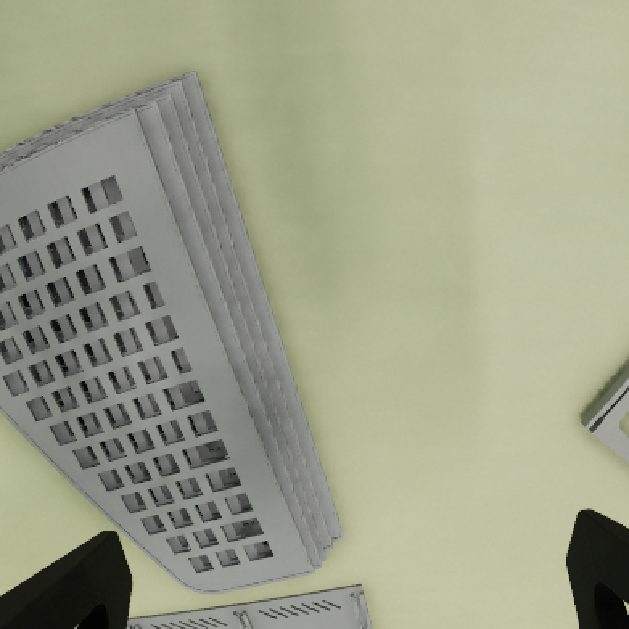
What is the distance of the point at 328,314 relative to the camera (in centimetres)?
29.3

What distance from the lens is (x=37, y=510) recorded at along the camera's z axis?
32.9cm

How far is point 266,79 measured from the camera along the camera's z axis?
0.844 feet

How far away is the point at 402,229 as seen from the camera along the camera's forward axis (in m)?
0.28

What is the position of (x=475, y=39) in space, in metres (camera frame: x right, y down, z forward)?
(0.071, -0.129, 0.251)

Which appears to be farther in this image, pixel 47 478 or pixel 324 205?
pixel 47 478

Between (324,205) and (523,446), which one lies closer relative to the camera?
(324,205)

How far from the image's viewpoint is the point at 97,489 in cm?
30.3

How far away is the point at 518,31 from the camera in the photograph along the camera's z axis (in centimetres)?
24.9

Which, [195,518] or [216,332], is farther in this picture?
[195,518]

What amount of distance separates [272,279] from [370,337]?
56mm

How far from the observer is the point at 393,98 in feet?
0.85

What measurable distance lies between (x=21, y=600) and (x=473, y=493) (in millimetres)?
296

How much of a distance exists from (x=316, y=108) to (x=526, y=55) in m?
0.10

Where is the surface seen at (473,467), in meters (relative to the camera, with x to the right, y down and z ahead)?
(0.090, 0.084, 0.322)

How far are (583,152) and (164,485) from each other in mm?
277

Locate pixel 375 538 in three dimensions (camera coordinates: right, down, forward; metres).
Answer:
(0.037, 0.132, 0.337)

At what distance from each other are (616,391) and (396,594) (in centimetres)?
18.9

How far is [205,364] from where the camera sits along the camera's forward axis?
281mm

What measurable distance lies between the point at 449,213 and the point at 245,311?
0.11 meters

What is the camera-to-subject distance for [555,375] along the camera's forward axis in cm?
30.4
